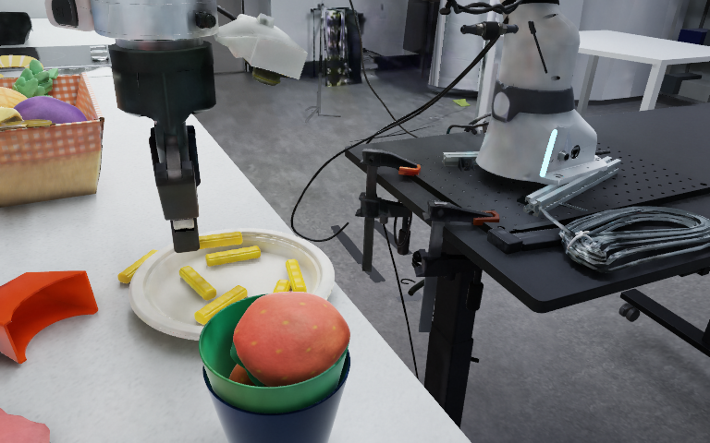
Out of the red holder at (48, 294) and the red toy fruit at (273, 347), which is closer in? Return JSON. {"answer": "red toy fruit"}
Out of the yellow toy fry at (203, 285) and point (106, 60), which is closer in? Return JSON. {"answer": "yellow toy fry at (203, 285)"}
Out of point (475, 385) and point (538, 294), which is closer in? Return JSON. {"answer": "point (538, 294)"}
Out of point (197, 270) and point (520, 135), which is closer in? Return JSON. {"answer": "point (197, 270)"}
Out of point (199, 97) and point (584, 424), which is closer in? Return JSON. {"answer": "point (199, 97)"}
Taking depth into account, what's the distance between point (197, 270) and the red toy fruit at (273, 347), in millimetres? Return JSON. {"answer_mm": 281}
